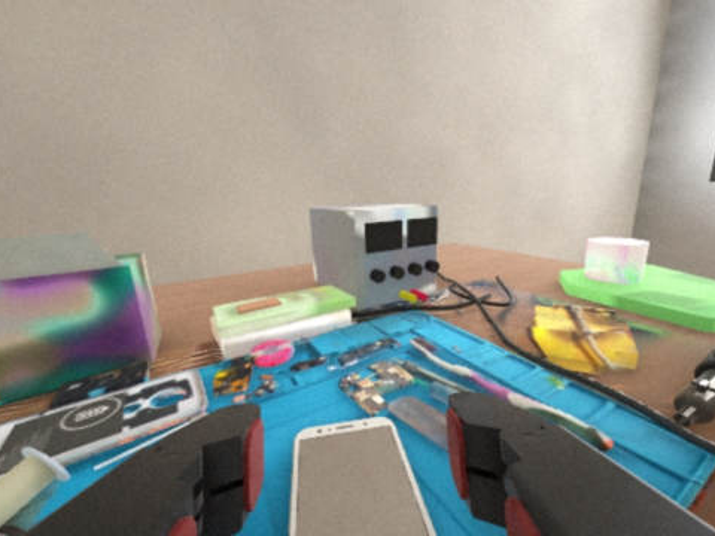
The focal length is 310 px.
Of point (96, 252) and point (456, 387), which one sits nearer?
point (456, 387)

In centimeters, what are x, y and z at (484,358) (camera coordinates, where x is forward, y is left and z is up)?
(31.7, -13.4, -9.5)

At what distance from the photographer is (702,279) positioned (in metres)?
0.491

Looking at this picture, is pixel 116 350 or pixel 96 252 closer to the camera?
pixel 96 252

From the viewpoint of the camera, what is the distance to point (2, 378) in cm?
28.6

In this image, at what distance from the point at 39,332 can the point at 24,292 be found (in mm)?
40

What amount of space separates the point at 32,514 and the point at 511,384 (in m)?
0.341

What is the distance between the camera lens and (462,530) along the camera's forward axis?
0.158 metres

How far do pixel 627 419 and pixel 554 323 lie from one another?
0.142 m

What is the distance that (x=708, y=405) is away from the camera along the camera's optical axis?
0.211 metres

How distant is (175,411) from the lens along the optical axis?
0.246m

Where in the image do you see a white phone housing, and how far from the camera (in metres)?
(78, 428), 0.233 metres

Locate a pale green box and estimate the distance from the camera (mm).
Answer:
(315,301), 409 mm

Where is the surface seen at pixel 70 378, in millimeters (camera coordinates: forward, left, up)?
(309, 284, -111)

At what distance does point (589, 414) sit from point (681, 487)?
61 millimetres

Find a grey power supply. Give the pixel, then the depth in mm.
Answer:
(385, 258), 472 mm

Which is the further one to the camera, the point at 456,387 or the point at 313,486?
the point at 456,387

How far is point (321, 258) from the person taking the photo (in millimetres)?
587

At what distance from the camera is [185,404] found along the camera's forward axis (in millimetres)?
254

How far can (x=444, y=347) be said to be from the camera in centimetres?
34.0
